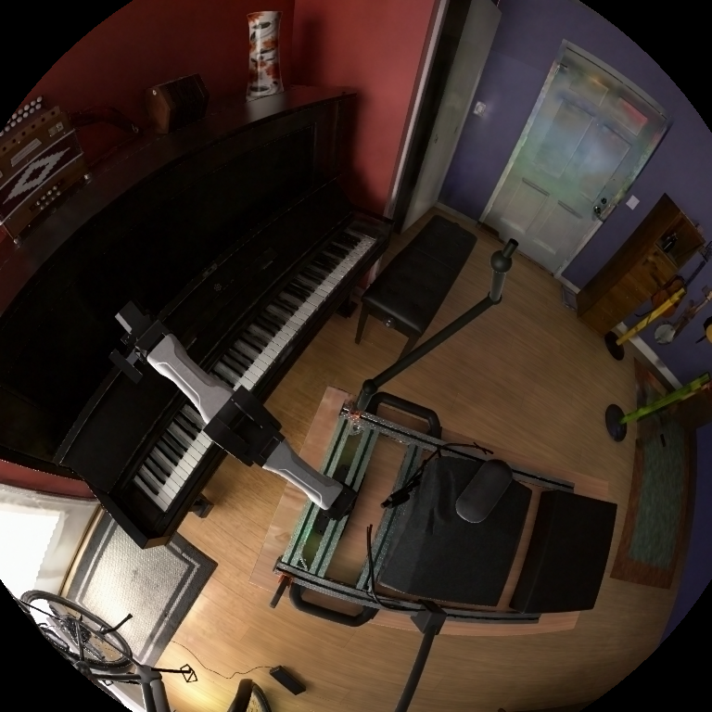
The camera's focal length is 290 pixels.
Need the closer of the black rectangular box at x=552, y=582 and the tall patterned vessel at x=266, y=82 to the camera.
The black rectangular box
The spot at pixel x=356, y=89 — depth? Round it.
33 in
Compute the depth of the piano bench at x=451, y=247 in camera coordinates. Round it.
63 in
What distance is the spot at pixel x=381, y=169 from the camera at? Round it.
45 in
